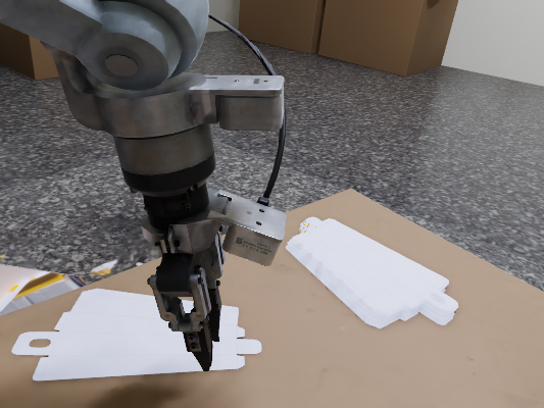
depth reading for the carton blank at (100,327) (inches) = 21
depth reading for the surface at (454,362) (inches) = 21
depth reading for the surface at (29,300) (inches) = 24
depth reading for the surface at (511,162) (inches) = 64
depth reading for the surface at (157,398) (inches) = 18
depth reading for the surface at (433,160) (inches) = 62
